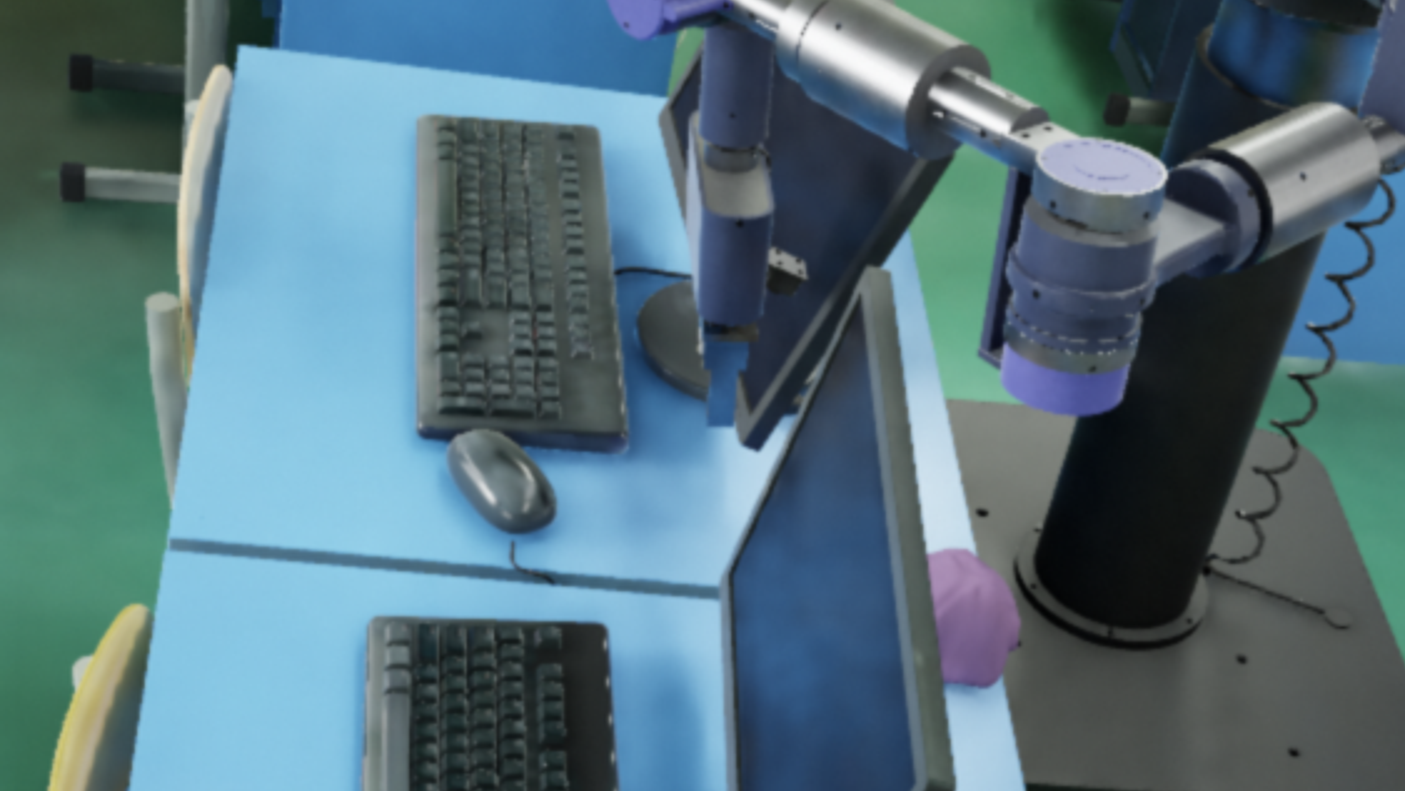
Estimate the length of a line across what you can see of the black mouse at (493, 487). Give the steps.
Actual size ≈ 5.6 cm
Edges: (471, 508), (528, 458)
Size in pixels = √((528 - 471)² + (508 - 458)²) = 76 px
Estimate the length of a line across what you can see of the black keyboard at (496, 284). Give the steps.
Actual size ≈ 16.2 cm
Edges: (417, 284), (616, 286)
Size in pixels = √((616 - 417)² + (286 - 284)²) = 199 px
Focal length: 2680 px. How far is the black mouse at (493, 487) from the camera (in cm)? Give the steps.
Distance = focal length × actual size / size in pixels = 2680 × 5.6 / 76 = 197.5 cm
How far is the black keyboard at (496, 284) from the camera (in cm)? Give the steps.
Distance = focal length × actual size / size in pixels = 2680 × 16.2 / 199 = 218.2 cm
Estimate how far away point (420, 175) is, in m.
2.283
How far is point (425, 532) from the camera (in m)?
1.952
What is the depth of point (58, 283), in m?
3.374
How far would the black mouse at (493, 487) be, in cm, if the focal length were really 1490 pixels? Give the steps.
Distance = focal length × actual size / size in pixels = 1490 × 5.6 / 76 = 109.8 cm
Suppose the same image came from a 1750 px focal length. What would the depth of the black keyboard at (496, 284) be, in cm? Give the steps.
Distance = focal length × actual size / size in pixels = 1750 × 16.2 / 199 = 142.5 cm
